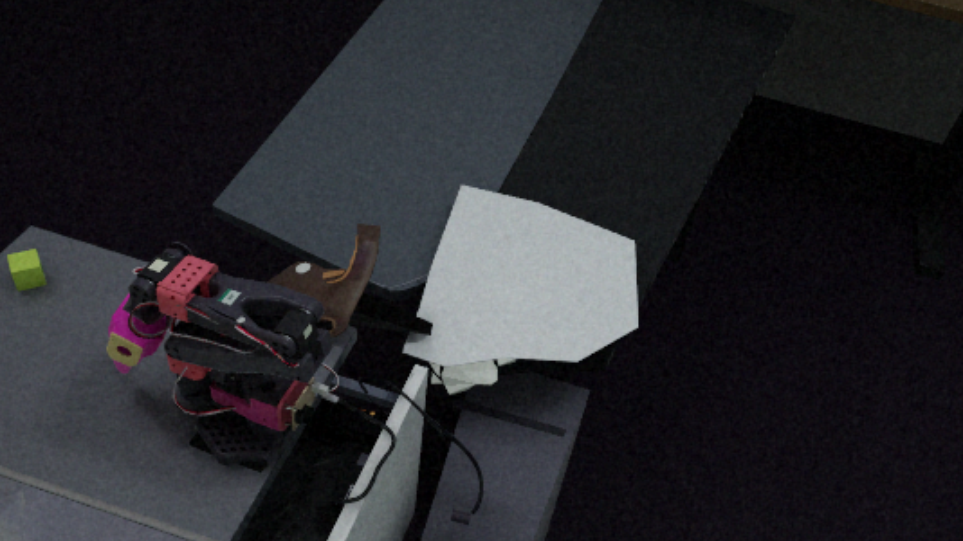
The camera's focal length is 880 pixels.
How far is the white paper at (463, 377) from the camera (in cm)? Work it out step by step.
Actual span ≈ 8.3 cm
Edge pixels: (431, 379), (497, 376)
Span in pixels = √((497 - 431)² + (379 - 376)²) = 66 px
Depth = focal length × actual span / span in pixels = 880 × 8.3 / 66 = 110.7 cm
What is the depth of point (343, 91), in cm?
155.4
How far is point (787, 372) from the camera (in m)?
2.078
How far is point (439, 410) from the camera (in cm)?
187.0
